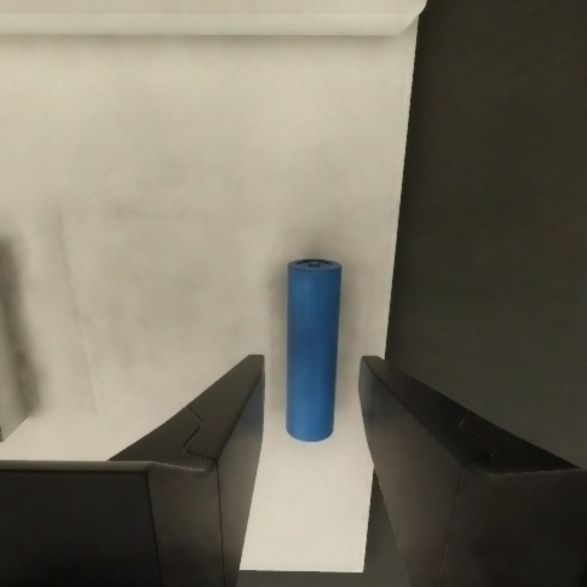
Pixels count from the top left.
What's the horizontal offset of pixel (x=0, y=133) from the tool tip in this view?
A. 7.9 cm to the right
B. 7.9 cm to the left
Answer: B
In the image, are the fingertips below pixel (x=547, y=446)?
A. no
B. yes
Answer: A
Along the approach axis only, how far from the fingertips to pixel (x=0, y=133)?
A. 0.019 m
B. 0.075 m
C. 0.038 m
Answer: A
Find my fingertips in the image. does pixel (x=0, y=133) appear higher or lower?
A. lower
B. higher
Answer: B
